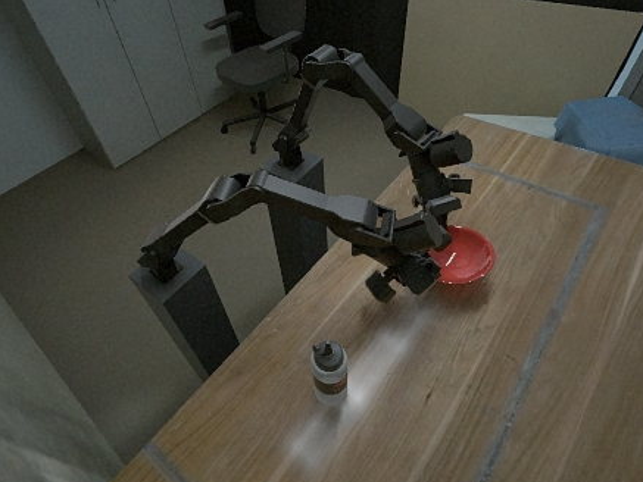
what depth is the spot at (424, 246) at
67.4 centimetres.
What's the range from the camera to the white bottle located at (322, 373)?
63.5 centimetres.
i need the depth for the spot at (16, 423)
89.6 centimetres.
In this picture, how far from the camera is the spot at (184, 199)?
242.9 centimetres.
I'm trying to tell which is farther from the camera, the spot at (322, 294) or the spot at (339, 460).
The spot at (322, 294).
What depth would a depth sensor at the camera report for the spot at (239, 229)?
223.4 centimetres.
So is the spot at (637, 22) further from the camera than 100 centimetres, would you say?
Yes.
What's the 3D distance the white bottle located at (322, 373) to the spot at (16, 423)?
82.0 centimetres.
